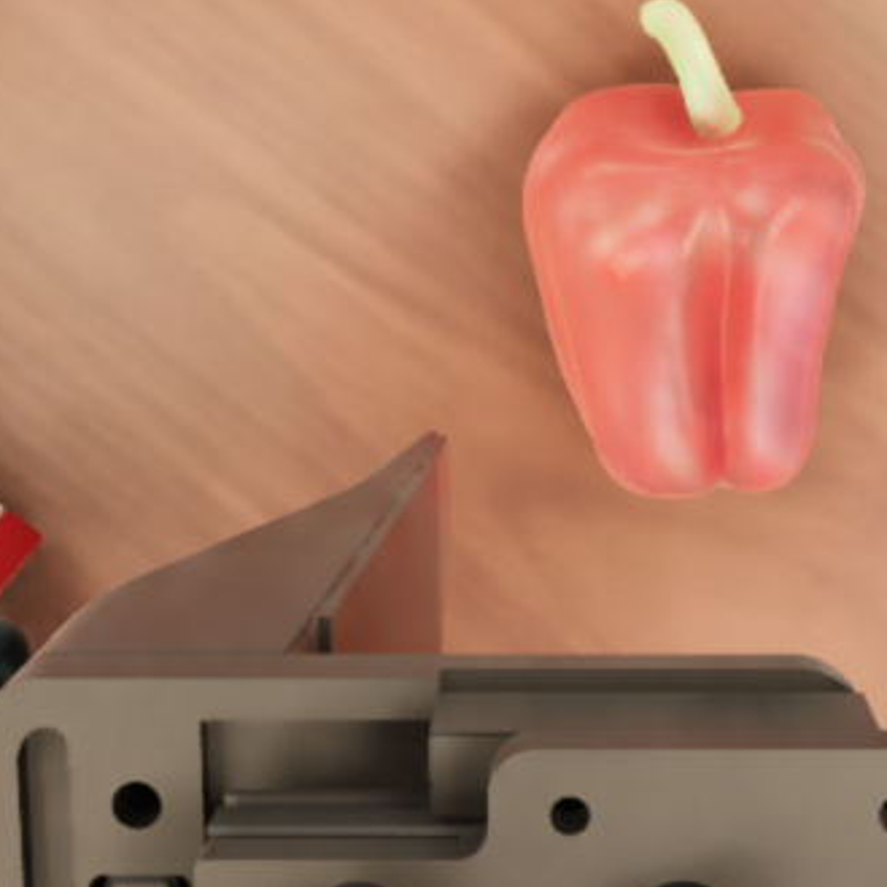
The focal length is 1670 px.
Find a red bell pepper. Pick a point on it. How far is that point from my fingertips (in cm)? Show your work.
Where the fingertips would meet: at (747, 484), depth ~ 19.7 cm
Red bell pepper: at (707, 359), depth ~ 24.3 cm
Forward = object depth - fingertip depth = 24.3 - 19.7 = 4.6 cm
Right of the fingertips ~ -0.1 cm
Down from the fingertips ~ -1.4 cm
Total distance = sqrt(forward**2 + right**2 + down**2) = sqrt(4.6**2 + (-0.1)**2 + (-1.4)**2) = 4.8 cm
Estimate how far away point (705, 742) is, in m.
0.10
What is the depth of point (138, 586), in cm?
13.3
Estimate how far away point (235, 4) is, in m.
0.27
